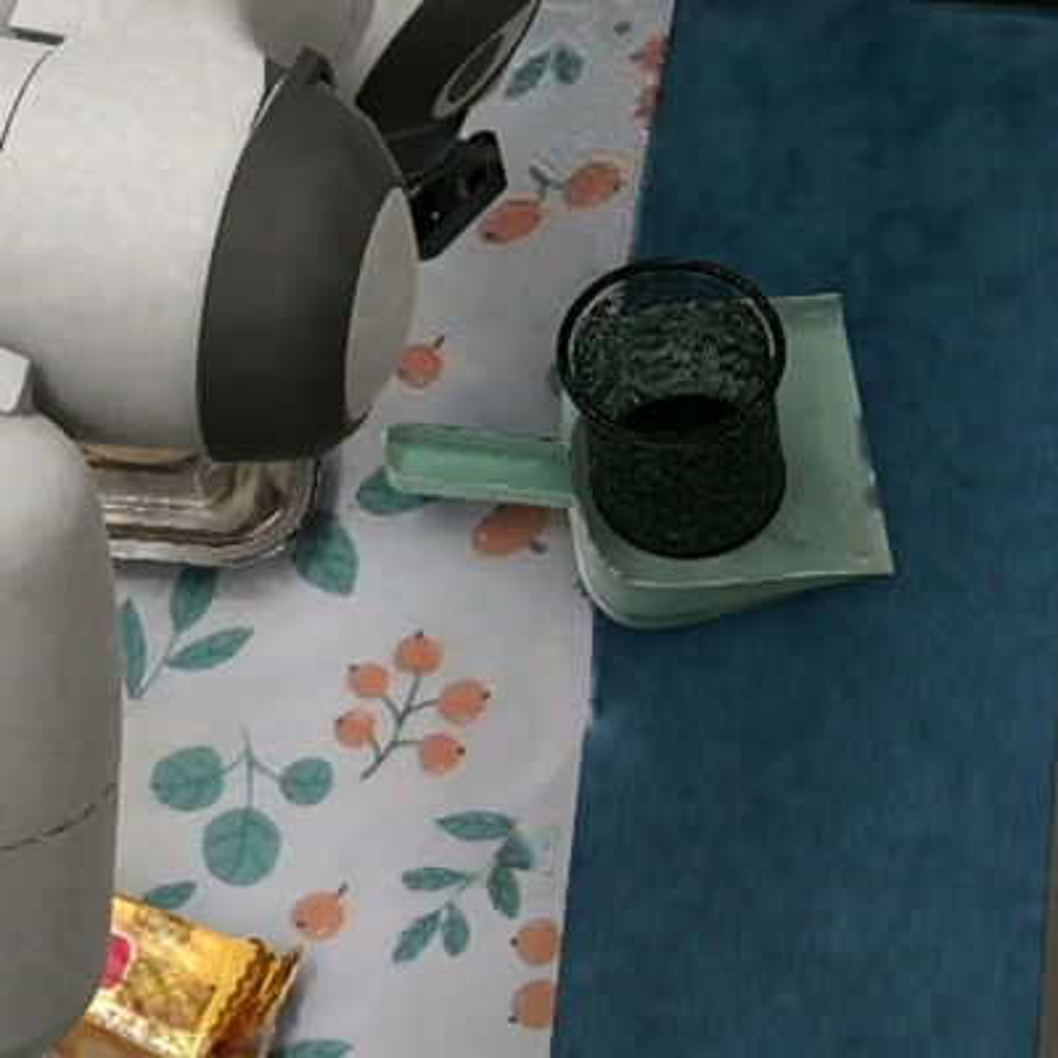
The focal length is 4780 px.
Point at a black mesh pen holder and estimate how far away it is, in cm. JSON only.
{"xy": [699, 490], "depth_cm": 196.8}
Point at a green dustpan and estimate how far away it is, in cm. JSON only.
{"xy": [443, 461], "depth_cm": 199.8}
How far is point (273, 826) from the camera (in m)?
1.938
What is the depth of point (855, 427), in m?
2.049
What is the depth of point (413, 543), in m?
2.015
